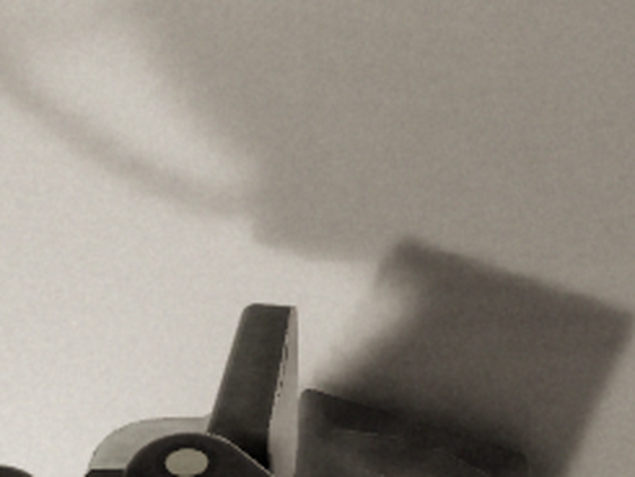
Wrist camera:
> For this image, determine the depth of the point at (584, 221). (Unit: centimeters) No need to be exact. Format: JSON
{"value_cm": 25}
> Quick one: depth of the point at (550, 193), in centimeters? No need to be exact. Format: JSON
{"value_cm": 25}
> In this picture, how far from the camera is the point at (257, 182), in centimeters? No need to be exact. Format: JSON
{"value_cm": 25}
